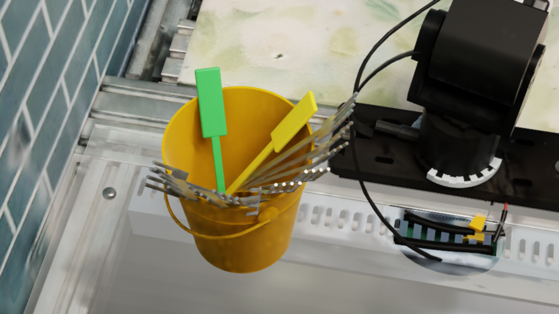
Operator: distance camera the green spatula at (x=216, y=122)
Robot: Approximately 0.730 m
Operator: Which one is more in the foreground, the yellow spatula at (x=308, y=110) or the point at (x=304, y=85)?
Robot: The yellow spatula at (x=308, y=110)
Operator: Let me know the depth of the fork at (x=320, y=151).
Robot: Approximately 0.667 m
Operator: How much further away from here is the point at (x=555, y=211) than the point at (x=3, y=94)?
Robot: Approximately 0.131 m
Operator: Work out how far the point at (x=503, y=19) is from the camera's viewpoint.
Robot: Approximately 0.712 m
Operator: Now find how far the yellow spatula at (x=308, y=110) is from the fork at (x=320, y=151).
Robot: Approximately 0.044 m
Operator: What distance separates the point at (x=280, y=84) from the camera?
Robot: Approximately 0.888 m
